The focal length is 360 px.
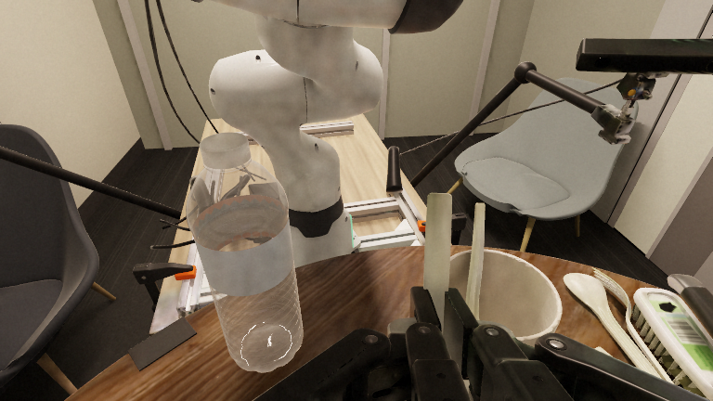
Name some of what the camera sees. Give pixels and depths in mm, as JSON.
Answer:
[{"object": "clear plastic water bottle", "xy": [246, 293], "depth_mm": 242}, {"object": "cream spoon", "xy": [576, 281], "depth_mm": 370}, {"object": "fork", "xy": [612, 284], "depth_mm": 361}]

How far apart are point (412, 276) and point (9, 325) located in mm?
1403

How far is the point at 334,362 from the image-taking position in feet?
0.342

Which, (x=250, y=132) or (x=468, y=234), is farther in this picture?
(x=468, y=234)

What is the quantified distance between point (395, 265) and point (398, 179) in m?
0.508

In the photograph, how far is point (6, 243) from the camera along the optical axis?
1.316 meters

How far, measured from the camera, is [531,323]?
0.269 m

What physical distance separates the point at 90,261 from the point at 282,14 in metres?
1.289

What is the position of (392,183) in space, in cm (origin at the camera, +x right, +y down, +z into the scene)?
(8.8, -4.2, 88.6)

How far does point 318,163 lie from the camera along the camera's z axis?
1.864ft

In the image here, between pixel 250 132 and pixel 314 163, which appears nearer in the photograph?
pixel 250 132

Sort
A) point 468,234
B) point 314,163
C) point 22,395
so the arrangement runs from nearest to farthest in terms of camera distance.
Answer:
1. point 314,163
2. point 22,395
3. point 468,234

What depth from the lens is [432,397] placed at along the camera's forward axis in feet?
0.277

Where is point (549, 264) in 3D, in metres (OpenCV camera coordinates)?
(0.217, 0.072, 0.407)

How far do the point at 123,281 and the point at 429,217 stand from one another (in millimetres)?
1998

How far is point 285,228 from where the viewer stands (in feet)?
0.793

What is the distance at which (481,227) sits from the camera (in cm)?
26.8

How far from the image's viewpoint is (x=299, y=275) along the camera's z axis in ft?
1.286
